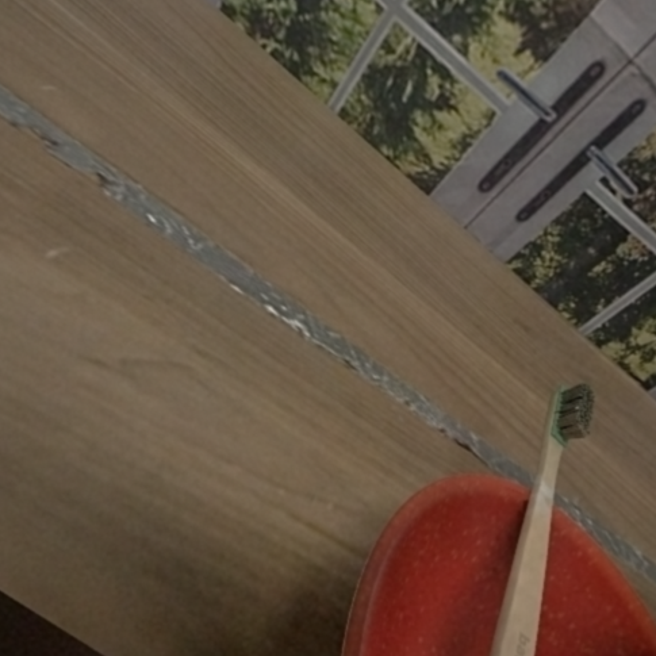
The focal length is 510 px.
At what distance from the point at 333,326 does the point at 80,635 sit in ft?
0.582

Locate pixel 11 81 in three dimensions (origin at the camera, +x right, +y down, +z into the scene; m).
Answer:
(-0.139, -0.107, 0.239)

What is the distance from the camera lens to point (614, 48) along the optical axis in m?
0.385

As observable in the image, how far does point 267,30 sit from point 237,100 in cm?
12.5

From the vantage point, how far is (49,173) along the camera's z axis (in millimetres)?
220

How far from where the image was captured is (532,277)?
1.673 ft

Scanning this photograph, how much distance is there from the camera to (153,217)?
24.1cm

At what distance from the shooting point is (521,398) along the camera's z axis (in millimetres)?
353

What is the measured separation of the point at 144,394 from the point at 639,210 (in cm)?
45.1

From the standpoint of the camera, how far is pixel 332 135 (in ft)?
1.389

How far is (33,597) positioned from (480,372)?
0.280 metres

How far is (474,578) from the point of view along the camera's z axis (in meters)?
0.190

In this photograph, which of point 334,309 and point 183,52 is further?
point 183,52

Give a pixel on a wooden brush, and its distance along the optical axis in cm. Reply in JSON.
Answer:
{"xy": [514, 621], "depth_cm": 15.3}

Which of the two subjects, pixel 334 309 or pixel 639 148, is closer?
pixel 334 309

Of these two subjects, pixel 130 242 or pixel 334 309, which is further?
pixel 334 309

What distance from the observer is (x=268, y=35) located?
1.463ft

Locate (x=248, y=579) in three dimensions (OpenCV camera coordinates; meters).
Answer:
(-0.026, 0.083, 0.162)
